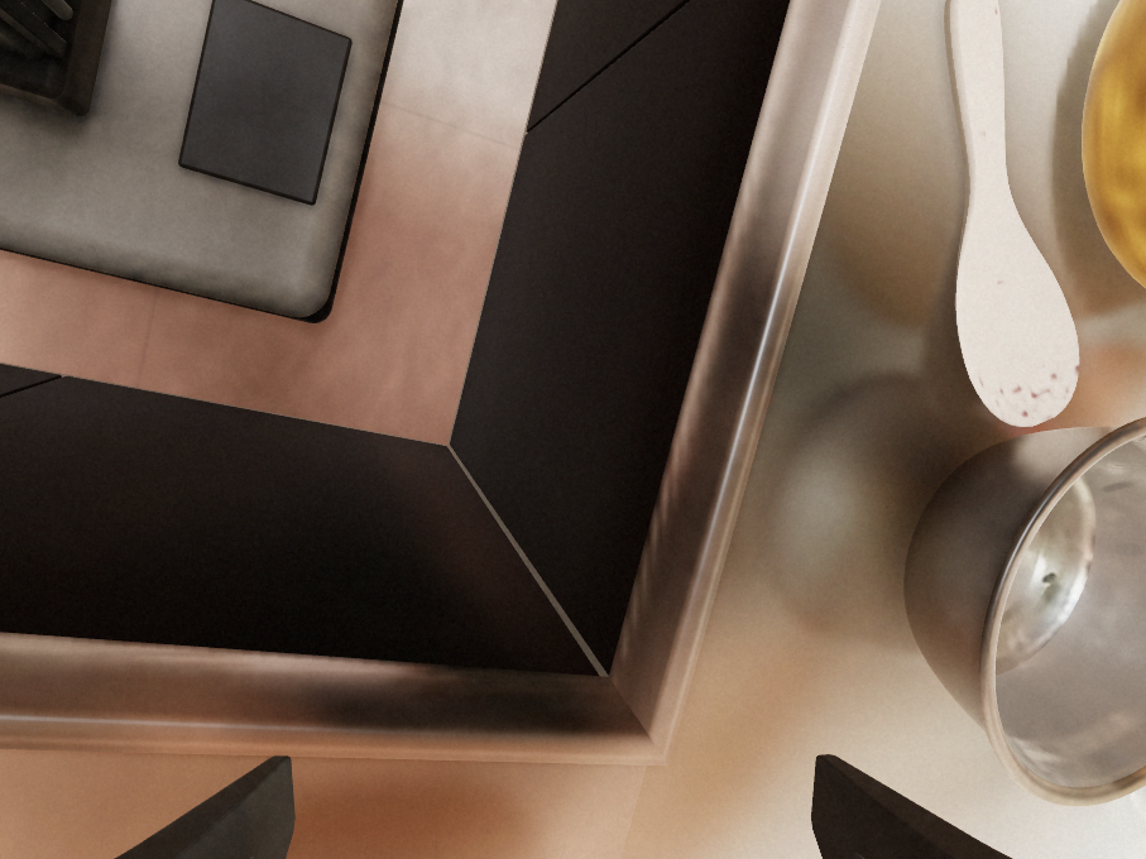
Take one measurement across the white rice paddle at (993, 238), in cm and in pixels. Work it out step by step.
Physical span ≈ 19.0 cm
Edges: (943, 24), (1038, 424)
Span in pixels = √((1038 − 943)² + (424 − 24)²) = 411 px
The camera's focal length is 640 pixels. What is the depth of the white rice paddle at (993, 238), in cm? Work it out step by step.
Depth = focal length × physical span ÷ span in pixels = 640 × 19.0 ÷ 411 = 29.6 cm
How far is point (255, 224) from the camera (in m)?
0.751
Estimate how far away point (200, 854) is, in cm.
8.0
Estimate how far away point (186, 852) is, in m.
0.077
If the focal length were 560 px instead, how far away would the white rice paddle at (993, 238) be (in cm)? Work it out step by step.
Depth = focal length × physical span ÷ span in pixels = 560 × 19.0 ÷ 411 = 25.9 cm
